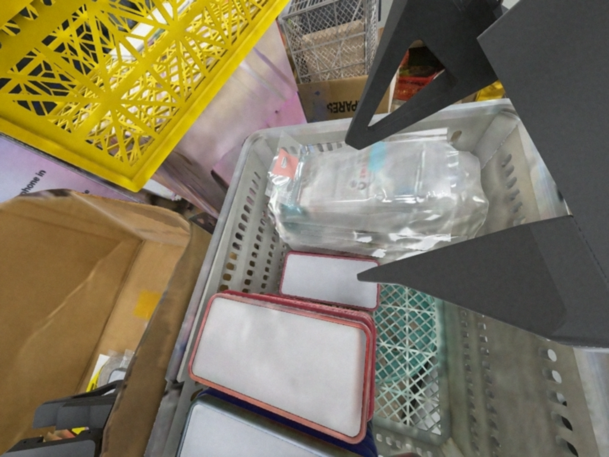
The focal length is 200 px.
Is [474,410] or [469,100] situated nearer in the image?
[474,410]

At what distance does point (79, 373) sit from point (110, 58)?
1.847ft

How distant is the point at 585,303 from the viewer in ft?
0.097

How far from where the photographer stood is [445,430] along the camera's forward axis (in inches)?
11.76

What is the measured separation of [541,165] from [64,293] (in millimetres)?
662

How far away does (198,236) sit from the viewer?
27.8 cm

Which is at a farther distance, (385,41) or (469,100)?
(469,100)

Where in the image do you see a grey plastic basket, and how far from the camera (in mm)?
(282,17), 689 mm

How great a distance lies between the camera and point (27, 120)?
5.49 inches

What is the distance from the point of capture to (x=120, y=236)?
0.421 metres

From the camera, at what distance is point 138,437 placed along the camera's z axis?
0.173 metres

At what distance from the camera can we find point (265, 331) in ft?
0.612

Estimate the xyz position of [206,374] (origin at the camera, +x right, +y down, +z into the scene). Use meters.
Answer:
(-0.089, 0.133, 0.187)

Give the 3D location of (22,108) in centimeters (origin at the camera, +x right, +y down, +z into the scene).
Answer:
(-18.8, -8.0, 13.6)

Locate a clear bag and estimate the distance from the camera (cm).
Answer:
(388, 171), 22.5 cm

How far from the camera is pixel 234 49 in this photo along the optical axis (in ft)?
0.772

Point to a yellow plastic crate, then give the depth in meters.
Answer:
(165, 141), 0.209 meters

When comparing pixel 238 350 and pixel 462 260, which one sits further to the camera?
pixel 238 350

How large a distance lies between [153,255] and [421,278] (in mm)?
524

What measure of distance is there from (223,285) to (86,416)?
16.6 centimetres
